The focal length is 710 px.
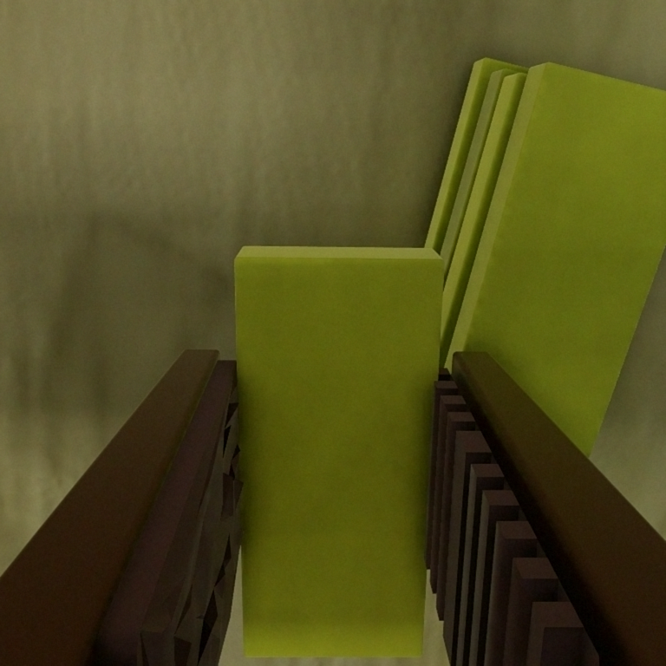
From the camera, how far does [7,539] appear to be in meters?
0.138

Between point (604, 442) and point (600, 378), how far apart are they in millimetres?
49

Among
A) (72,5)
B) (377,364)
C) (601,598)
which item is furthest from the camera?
(72,5)

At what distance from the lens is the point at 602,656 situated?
0.118 feet

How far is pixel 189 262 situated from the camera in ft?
0.405

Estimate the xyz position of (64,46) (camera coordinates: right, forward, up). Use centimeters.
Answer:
(-4.3, 11.3, 4.6)

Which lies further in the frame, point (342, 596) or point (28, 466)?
point (28, 466)

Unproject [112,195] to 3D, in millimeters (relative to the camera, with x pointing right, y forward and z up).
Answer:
(-37, 120, 23)

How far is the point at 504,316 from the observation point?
0.286 feet

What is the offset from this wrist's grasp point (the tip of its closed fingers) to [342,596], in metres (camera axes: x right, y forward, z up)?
(0.001, 0.000, -0.016)

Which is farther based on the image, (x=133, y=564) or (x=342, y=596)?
(x=342, y=596)

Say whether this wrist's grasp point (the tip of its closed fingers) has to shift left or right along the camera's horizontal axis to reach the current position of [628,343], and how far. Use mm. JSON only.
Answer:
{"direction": "right", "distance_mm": 36}

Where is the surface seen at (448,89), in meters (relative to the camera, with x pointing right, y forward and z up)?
(0.019, 0.116, 0.039)

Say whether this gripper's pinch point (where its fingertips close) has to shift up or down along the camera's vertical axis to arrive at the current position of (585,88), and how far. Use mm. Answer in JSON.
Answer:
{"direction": "up", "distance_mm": 40}

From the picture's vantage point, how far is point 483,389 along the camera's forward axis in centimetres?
6.5

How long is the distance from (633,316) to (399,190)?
0.047 meters

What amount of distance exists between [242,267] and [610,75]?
0.080 m

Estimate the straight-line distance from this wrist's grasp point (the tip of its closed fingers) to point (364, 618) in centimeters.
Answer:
1.9

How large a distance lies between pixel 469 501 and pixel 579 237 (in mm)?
44

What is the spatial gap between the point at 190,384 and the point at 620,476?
0.100 m

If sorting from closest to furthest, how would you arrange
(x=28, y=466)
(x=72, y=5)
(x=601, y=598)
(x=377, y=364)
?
1. (x=601, y=598)
2. (x=377, y=364)
3. (x=72, y=5)
4. (x=28, y=466)

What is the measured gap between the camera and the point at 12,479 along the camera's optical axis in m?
0.135

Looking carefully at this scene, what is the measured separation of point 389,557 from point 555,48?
8.4 centimetres

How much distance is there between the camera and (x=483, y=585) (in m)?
0.049

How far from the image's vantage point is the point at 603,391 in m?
0.090

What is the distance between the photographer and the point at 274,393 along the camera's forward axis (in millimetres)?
71
